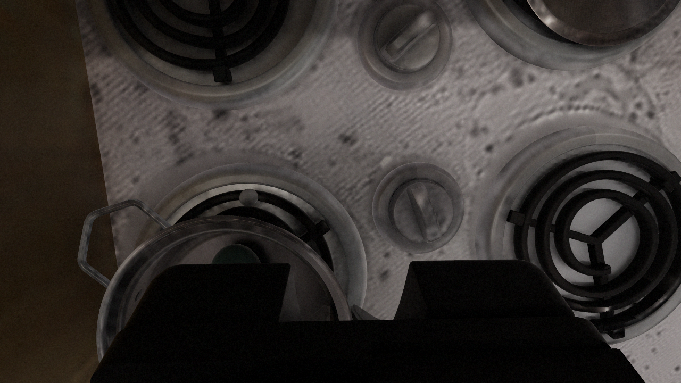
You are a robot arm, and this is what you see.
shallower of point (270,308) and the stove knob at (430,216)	Point (270,308)
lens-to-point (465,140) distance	20.9cm
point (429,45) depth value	19.2cm
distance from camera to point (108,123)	20.2cm
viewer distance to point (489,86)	20.6cm
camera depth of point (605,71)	20.8cm
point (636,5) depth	18.5cm
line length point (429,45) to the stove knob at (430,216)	9.2cm
